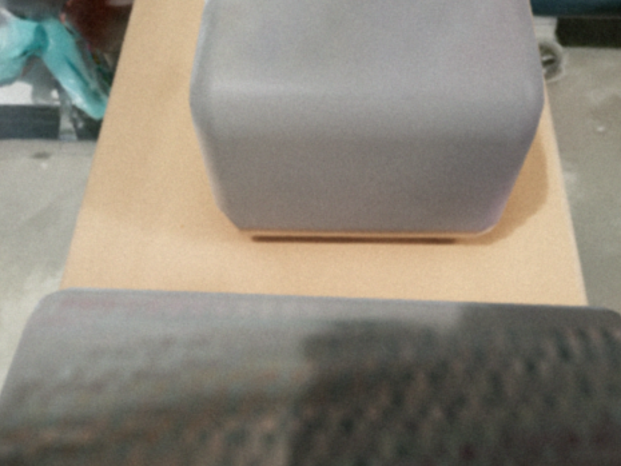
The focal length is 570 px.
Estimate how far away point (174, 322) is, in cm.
7.2
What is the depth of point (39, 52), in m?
0.89
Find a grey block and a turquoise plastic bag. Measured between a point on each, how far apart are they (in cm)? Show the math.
Grey block: pixel (366, 94), depth: about 10.7 cm
Turquoise plastic bag: pixel (60, 51), depth: about 86.2 cm
Offset in the image plane: about 49.3 cm
Depth offset = 86.2 - 10.7 = 75.5 cm
Straight-line distance = sqrt(offset in the image plane^2 + depth offset^2) = sqrt(49.3^2 + 75.5^2) = 90.2 cm
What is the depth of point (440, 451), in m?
0.06
